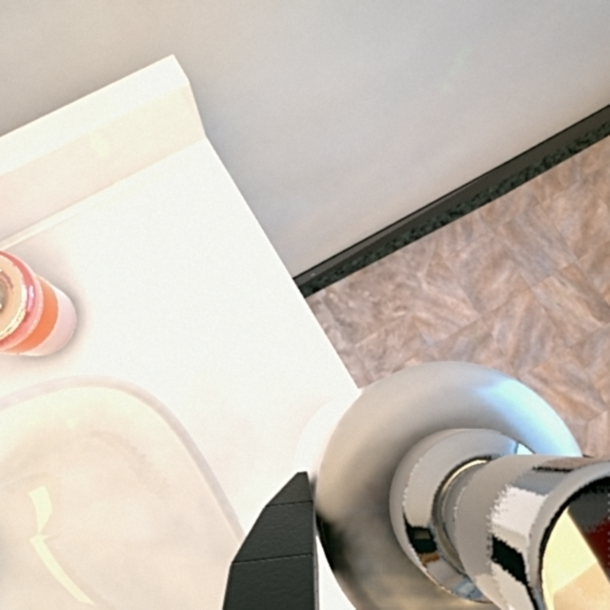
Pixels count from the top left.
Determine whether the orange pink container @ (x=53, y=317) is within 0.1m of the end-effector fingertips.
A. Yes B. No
B
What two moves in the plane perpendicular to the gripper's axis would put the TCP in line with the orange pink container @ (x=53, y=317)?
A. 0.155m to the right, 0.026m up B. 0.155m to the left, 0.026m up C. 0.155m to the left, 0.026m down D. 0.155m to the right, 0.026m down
B
